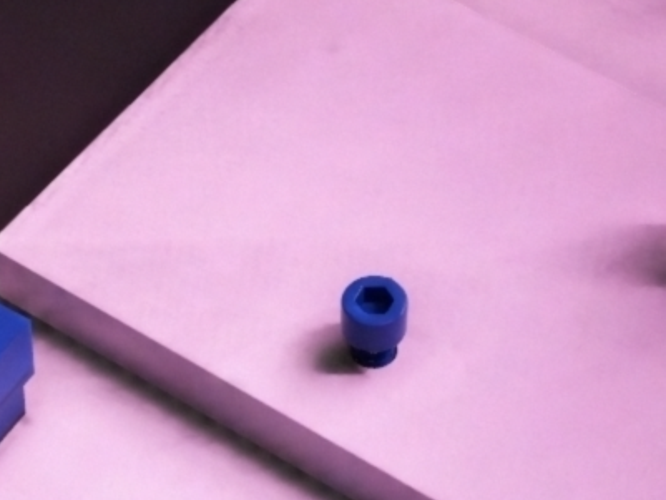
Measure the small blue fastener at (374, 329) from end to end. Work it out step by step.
Physical size ≈ 1.8 cm
Endpoints: (374, 276), (374, 368)
Apparent size = 368 − 276 = 92 px
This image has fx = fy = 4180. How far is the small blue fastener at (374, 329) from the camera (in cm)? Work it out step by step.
Distance from the camera = focal length × physical size ÷ apparent size = 4180 × 1.8 ÷ 92 = 81.8 cm
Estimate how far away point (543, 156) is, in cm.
81.2
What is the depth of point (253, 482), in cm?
78.3
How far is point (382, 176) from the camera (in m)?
0.811
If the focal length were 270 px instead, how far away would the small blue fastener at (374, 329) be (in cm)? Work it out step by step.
Distance from the camera = focal length × physical size ÷ apparent size = 270 × 1.8 ÷ 92 = 5.3 cm
